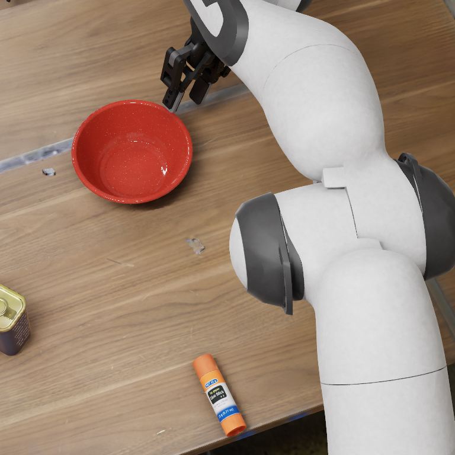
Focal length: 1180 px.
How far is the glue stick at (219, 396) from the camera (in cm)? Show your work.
True size ≈ 8.3 cm
Edges: (208, 372), (237, 433)
Apparent size = sqrt((237 - 208)^2 + (433 - 372)^2) = 68 px
Depth = focal length * true size / apparent size = 1180 * 8.3 / 68 = 144.0 cm
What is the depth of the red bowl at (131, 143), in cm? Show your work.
True size ≈ 16.2 cm
Edges: (71, 151), (192, 151)
Apparent size = 192 - 71 = 121 px
Depth = focal length * true size / apparent size = 1180 * 16.2 / 121 = 158.0 cm
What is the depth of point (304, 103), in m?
1.074
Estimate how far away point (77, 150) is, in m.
1.581
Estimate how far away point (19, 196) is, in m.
1.604
